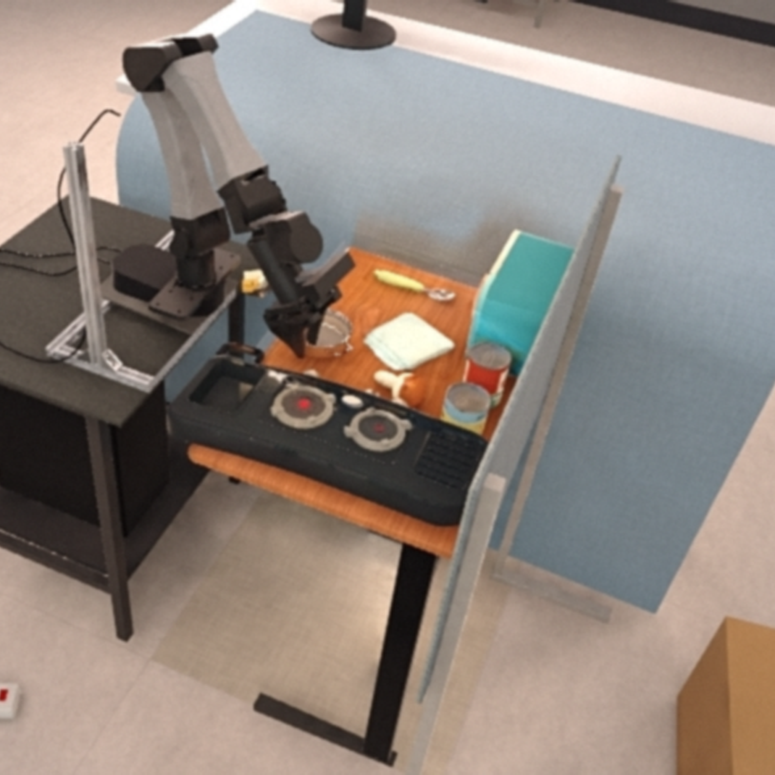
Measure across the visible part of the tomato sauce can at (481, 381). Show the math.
Actual size: about 6.1 cm
Edge pixels: (463, 377), (503, 386)
Size in the image = sqrt((503 - 463)^2 + (386 - 377)^2) = 41 px
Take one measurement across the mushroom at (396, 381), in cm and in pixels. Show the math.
Actual size: about 8.4 cm
Edge pixels: (378, 371), (424, 396)
Size in the image = sqrt((424 - 378)^2 + (396 - 371)^2) = 52 px
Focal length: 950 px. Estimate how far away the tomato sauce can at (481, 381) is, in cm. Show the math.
Distance = focal length * actual size / size in the image = 950 * 6.1 / 41 = 141.3 cm
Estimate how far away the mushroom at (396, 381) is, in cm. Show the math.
Distance = focal length * actual size / size in the image = 950 * 8.4 / 52 = 153.5 cm
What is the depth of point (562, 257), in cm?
149.8
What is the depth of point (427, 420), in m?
1.35
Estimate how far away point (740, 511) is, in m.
2.26
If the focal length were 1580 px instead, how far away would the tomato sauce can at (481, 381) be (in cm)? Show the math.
Distance = focal length * actual size / size in the image = 1580 * 6.1 / 41 = 235.1 cm
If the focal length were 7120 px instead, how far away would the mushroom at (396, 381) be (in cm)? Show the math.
Distance = focal length * actual size / size in the image = 7120 * 8.4 / 52 = 1150.2 cm
